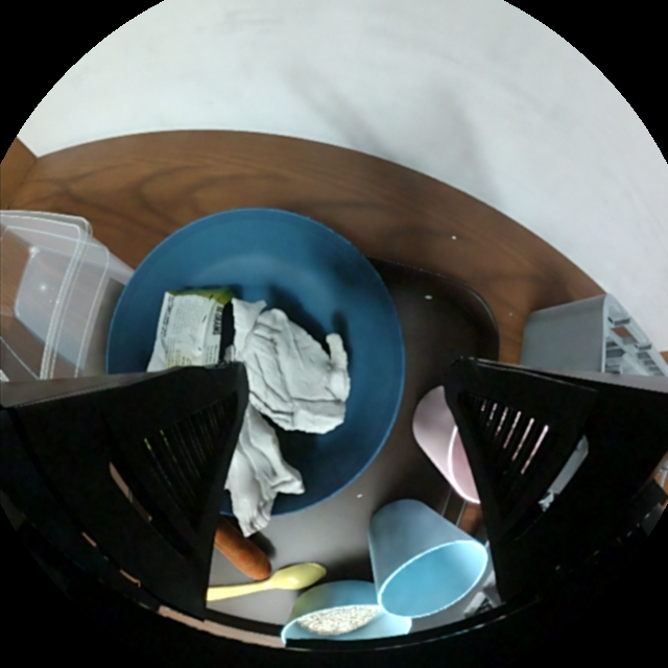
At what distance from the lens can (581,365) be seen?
13.7cm

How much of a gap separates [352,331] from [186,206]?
204 mm

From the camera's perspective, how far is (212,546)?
0.153 ft

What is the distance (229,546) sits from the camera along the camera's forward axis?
14.3cm

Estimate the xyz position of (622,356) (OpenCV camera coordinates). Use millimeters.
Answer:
(367, 29, 178)

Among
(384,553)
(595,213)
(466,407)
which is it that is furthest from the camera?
(595,213)

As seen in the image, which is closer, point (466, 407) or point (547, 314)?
point (466, 407)

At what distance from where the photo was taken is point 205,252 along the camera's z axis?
6.83 inches

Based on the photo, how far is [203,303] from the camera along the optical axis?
0.163 metres

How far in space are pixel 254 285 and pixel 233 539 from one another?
20.7 centimetres

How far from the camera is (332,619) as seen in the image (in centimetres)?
14.4

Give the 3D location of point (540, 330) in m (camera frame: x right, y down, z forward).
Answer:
(0.202, -0.004, 0.196)

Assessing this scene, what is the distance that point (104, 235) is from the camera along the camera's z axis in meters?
0.193

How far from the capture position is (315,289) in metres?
0.196

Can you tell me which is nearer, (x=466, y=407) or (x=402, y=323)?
(x=466, y=407)

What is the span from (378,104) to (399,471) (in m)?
0.320

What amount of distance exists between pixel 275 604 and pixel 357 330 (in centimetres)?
29.5
